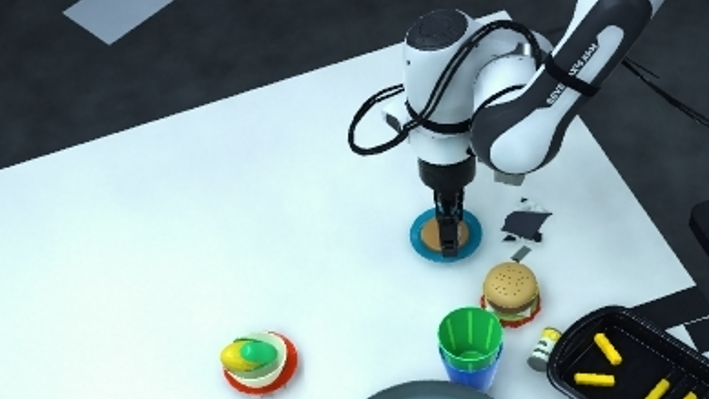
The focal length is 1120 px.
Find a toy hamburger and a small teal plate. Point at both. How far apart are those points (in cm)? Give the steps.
Toy hamburger: at (505, 277), depth ~ 143.8 cm
Small teal plate: at (463, 250), depth ~ 153.5 cm
Offset across the image ~ 6.5 cm
Depth offset = 153.5 - 143.8 = 9.7 cm
Distance = sqrt(offset across the image**2 + depth offset**2) = sqrt(6.5**2 + 9.7**2) = 11.7 cm
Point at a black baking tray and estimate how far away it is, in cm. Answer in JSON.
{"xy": [631, 337], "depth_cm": 144.2}
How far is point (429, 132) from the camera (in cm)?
132.9
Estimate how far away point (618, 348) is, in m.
1.434
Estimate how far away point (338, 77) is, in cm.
175.3
